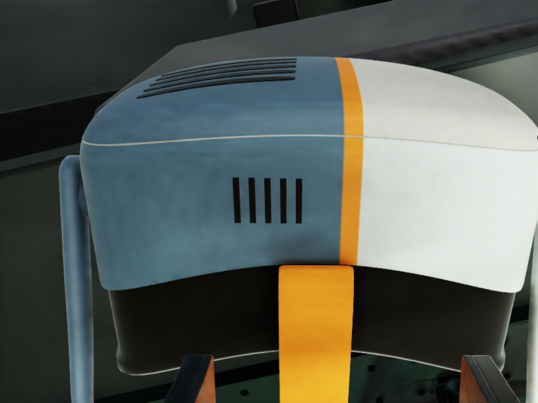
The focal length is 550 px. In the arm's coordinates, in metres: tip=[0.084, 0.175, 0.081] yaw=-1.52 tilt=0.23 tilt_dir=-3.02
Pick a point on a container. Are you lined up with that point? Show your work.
Container: at (292, 181)
Where the gripper would land: (332, 295)
Error right in the picture ≈ -0.013 m
Error up in the picture ≈ 0.038 m
Picture right, in the arm's axes = (cos(yaw), sin(yaw)) = (cos(-1.52), sin(-1.52)) = (0.051, -0.999)
Picture up, in the arm's axes = (-sin(yaw), cos(yaw)) = (0.999, 0.051)
Move = error right × picture right + error up × picture up = -0.013 × (0.051, -0.999) + 0.038 × (0.999, 0.051) = (0.037, 0.015) m
Goal = tip + move = (0.084, 0.175) + (0.037, 0.015) = (0.121, 0.190) m
Distance to move = √(0.037² + 0.015²) = 0.040 m
Lined up (within 0.02 m)? 0.040 ≥ 0.02, so no
